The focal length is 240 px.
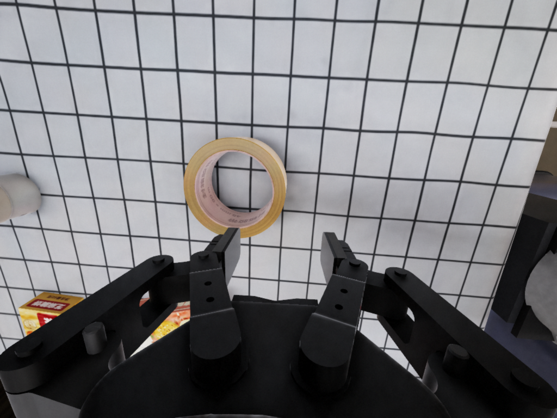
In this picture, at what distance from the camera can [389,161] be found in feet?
0.842

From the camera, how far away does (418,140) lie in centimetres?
24.9

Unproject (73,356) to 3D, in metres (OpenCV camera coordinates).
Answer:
(-0.057, 0.041, 0.067)

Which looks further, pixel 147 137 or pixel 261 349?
pixel 147 137

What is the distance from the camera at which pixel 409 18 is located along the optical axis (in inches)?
8.56

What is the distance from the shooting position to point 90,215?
29.7 centimetres

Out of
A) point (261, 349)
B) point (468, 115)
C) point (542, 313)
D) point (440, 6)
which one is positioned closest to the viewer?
point (261, 349)

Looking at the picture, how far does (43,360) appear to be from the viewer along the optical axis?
5.9cm

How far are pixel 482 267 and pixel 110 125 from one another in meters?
0.462

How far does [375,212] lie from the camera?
275mm

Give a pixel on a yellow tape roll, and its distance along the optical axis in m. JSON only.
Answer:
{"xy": [199, 196], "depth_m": 0.237}

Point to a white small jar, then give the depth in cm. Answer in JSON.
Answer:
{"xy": [18, 196], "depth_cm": 26.8}

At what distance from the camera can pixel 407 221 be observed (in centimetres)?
27.6

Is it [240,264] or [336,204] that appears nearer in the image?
[336,204]

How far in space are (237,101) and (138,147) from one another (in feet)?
0.407

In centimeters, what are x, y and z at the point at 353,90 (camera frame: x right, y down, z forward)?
(7.5, -11.8, 23.8)

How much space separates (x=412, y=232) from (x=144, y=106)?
33.0 cm

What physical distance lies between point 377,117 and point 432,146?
66 millimetres

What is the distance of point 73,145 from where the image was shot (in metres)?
0.271
